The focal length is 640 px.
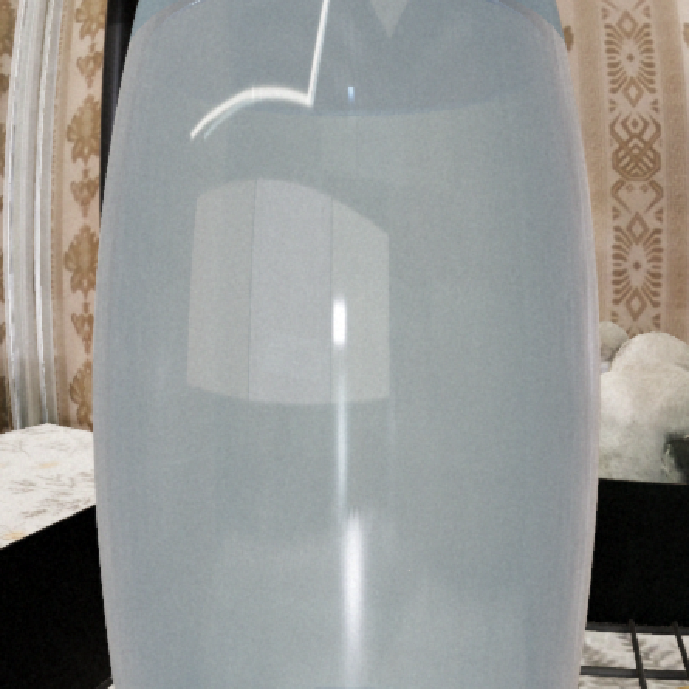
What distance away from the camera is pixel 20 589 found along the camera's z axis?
0.12 m

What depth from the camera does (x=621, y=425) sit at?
9.91 inches

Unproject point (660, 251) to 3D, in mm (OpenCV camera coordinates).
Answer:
(191, -59, 351)

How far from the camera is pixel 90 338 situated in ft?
1.97

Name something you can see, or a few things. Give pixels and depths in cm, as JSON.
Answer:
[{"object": "black dish rack", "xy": [0, 606], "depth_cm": 11.3}, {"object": "blue grey cup", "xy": [359, 603], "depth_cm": 5.8}]

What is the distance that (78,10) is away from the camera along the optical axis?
58.1 centimetres

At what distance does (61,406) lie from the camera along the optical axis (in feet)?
2.08

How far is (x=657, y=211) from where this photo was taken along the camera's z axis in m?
0.35

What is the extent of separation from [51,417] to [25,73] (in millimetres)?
369

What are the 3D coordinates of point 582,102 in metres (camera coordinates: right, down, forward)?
(0.150, -0.156, 0.366)

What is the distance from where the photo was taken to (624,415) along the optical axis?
0.25m

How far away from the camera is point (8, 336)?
1.994ft
